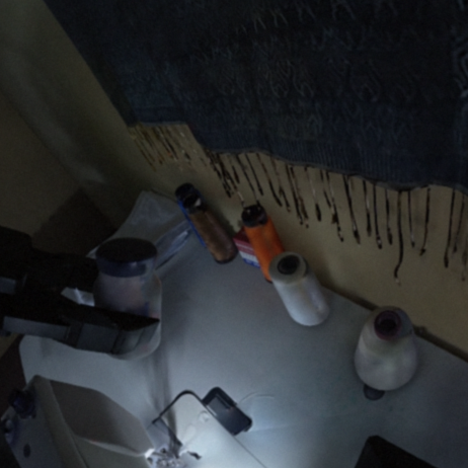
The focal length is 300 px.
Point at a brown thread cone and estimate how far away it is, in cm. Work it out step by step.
Pixel: (212, 231)
Edge pixels: (190, 194), (230, 262)
Size in the image = sqrt((230 - 190)^2 + (262 - 194)^2) = 79 px
Physical size: about 13.4 cm
Distance = focal length * physical size / size in the image = 300 * 13.4 / 79 = 50.9 cm
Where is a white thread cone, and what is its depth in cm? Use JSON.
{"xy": [378, 367], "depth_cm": 26.8}
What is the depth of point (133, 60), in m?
0.264
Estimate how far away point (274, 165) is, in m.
0.261
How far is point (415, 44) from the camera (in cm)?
9.3
